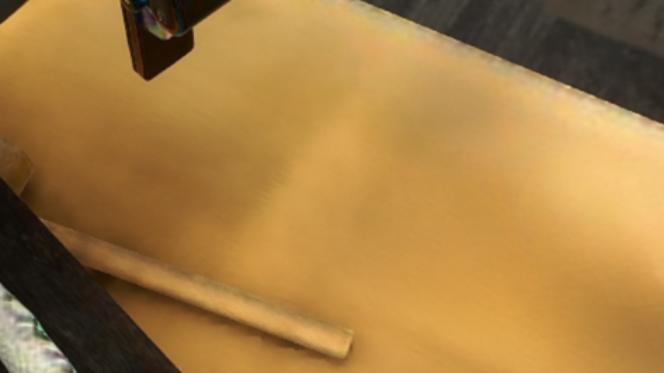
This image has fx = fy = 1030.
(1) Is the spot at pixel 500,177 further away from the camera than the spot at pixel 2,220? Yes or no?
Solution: yes
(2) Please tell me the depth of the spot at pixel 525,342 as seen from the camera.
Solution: ~15.9 in
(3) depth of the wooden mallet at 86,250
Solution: ~15.7 in
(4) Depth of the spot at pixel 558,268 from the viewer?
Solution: ~16.6 in
